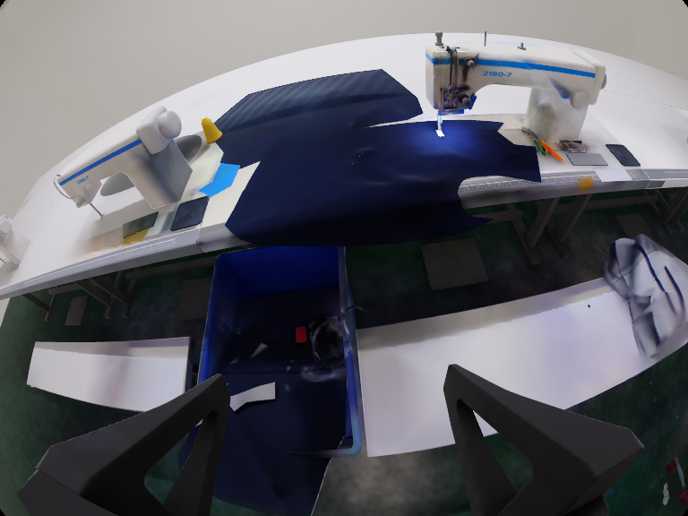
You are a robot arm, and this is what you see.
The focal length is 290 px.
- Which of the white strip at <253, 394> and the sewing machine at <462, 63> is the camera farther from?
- The white strip.
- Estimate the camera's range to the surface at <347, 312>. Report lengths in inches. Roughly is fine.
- 29 inches.
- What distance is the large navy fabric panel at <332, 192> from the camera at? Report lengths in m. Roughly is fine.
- 0.59 metres.
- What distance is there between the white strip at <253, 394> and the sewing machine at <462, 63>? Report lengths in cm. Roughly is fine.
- 90 centimetres.
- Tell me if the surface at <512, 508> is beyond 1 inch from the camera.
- Yes.
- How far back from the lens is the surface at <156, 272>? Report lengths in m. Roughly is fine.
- 1.41 metres.
